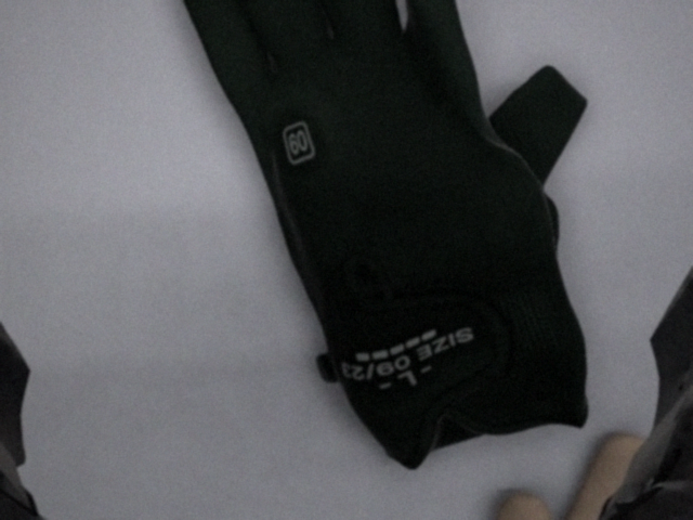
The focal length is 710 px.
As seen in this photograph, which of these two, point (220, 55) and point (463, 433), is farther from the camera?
point (463, 433)

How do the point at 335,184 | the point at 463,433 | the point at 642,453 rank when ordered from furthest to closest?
the point at 463,433, the point at 335,184, the point at 642,453

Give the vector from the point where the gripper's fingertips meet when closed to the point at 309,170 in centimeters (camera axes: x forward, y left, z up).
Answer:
(9.3, 1.0, 0.9)

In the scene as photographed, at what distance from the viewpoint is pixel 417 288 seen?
0.230 metres

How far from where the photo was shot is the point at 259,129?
0.231 metres

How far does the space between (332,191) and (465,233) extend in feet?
0.144

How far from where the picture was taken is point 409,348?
23.5cm

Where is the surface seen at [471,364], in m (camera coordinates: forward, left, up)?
(0.237, -0.042, -0.035)

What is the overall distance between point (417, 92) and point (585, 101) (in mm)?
63

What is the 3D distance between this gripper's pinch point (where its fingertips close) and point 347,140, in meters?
0.092

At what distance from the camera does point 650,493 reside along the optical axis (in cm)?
7.1

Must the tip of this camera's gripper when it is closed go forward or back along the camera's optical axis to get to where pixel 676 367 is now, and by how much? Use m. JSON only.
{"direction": "back", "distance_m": 0.021}

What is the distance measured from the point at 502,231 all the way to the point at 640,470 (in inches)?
5.44

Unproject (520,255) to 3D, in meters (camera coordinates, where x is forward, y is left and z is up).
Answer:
(0.227, -0.056, 0.002)

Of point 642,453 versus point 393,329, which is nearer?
point 642,453

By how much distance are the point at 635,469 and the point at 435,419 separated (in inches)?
5.80

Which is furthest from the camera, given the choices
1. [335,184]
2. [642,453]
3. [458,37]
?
[335,184]

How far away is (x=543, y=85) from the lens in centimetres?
22.6

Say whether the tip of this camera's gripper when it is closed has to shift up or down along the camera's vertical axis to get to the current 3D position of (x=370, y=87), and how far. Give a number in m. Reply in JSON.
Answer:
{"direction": "up", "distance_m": 0.034}

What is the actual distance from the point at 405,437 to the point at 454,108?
0.367 ft

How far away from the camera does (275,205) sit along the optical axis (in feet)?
0.801

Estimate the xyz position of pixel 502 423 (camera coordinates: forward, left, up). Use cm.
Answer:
(25.1, -5.5, -5.8)

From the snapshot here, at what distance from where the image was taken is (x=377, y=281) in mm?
229

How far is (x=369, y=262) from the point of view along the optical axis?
227mm

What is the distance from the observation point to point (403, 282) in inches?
9.04

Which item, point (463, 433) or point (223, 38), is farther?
point (463, 433)
